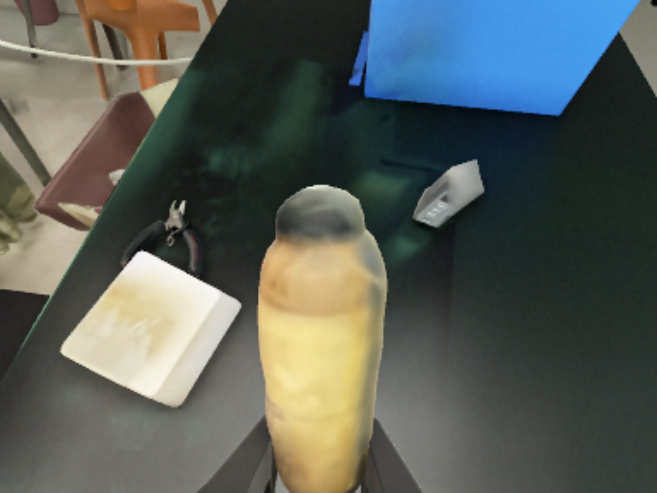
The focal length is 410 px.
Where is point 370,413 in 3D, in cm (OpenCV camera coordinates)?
(0.8, 3.4, 8.5)

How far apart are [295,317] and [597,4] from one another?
46.6 cm

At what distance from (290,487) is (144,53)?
152.3 centimetres

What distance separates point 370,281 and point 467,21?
0.42 metres

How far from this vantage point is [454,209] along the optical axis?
37.0cm

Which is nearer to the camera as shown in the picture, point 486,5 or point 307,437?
point 307,437

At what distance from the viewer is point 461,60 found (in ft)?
1.45

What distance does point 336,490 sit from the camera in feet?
0.28

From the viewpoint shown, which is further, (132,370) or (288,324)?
(132,370)

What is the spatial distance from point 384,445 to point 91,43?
5.840 feet

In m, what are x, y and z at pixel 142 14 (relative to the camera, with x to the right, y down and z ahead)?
(-0.548, -0.682, 1.204)

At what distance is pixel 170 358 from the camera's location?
0.25 meters

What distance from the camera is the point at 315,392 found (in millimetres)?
75

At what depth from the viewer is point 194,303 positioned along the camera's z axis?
0.910 feet

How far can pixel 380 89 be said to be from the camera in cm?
47.7

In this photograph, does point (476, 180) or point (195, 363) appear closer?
point (195, 363)

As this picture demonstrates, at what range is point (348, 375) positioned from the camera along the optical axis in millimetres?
76
